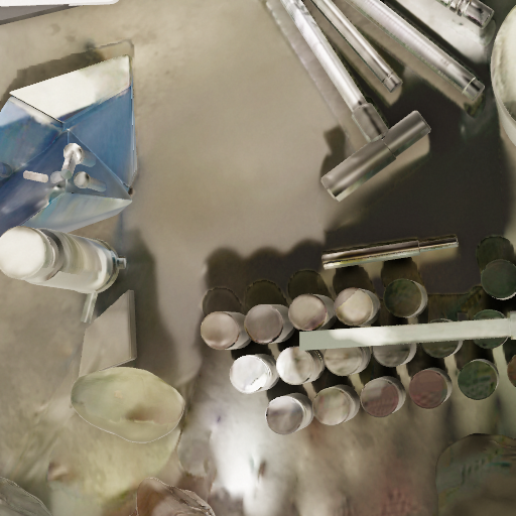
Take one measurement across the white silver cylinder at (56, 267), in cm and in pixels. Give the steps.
Real span ≈ 5.9 cm
Opposite edges: (53, 287), (63, 232)
Span in the image = √((63 - 53)² + (287 - 232)²) = 56 px
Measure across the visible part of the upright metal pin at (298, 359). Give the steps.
Real span ≈ 3.9 cm
Opposite edges: (296, 346), (304, 382)
Span in the image = √((304 - 296)² + (382 - 346)²) = 37 px
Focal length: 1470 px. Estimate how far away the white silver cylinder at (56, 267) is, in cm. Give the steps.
Distance from the camera = focal length · real span / span in the image = 1470 · 5.9 / 56 = 154.9 cm
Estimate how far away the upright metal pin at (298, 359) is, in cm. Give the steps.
Distance from the camera = focal length · real span / span in the image = 1470 · 3.9 / 37 = 154.9 cm
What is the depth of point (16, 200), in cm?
157.8
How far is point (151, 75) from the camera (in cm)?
169.7
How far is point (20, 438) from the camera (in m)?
1.708
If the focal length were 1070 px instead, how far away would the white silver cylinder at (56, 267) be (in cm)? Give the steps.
Distance from the camera = focal length · real span / span in the image = 1070 · 5.9 / 56 = 112.7 cm
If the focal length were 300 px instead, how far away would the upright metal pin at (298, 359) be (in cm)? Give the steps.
Distance from the camera = focal length · real span / span in the image = 300 · 3.9 / 37 = 31.6 cm
